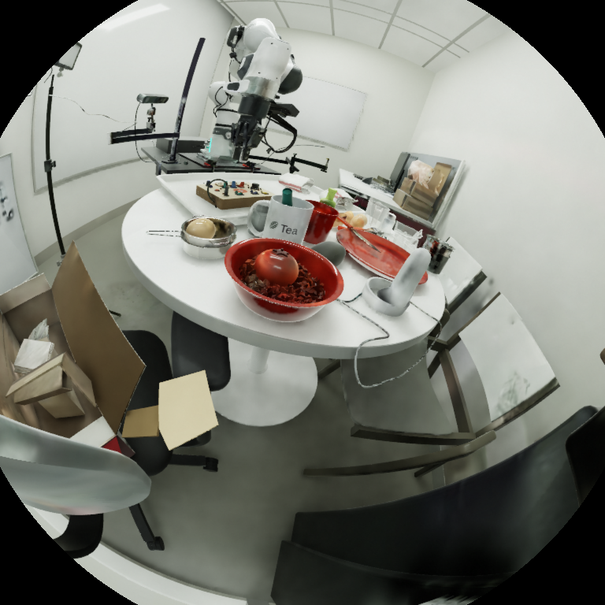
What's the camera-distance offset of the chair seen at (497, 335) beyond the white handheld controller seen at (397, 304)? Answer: 276 millimetres
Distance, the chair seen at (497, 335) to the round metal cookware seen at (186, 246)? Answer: 971 millimetres
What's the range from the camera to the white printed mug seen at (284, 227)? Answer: 409 millimetres
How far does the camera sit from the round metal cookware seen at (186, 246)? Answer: 355 millimetres
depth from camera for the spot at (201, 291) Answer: 307 millimetres
